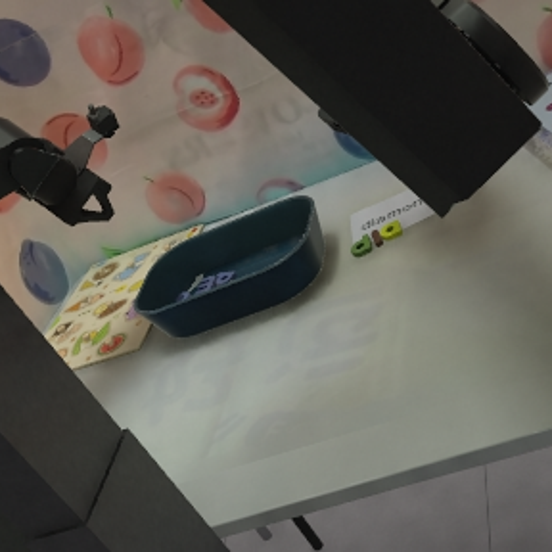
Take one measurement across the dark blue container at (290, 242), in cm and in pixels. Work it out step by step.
Physical size ≈ 24.9 cm
Edge pixels: (135, 312), (323, 234)
Size in pixels = sqrt((323 - 135)^2 + (312 - 234)^2) = 204 px
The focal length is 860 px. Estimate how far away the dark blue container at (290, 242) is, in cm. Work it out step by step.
Depth = focal length * physical size / size in pixels = 860 * 24.9 / 204 = 105.0 cm
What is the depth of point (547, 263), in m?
0.825
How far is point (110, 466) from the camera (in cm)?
50.8
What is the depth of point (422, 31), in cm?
46.8
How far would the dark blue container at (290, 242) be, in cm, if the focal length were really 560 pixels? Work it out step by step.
Depth = focal length * physical size / size in pixels = 560 * 24.9 / 204 = 68.4 cm
